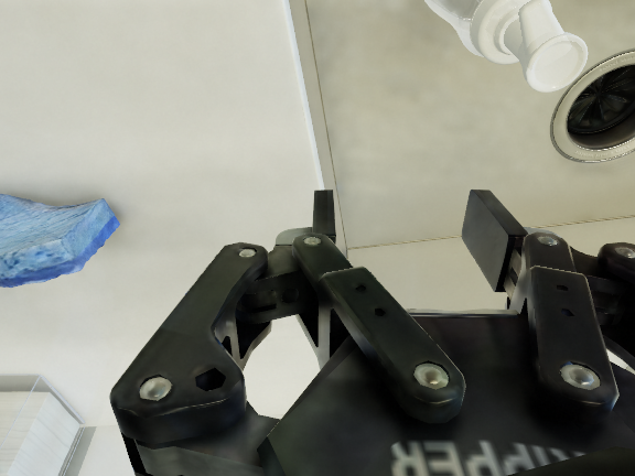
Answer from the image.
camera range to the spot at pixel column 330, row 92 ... 39.6 centimeters
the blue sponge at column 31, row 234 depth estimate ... 23.3 centimeters
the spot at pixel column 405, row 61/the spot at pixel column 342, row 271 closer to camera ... the spot at pixel column 342, row 271
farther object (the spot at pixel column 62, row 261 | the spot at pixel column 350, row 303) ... the spot at pixel column 62, row 261
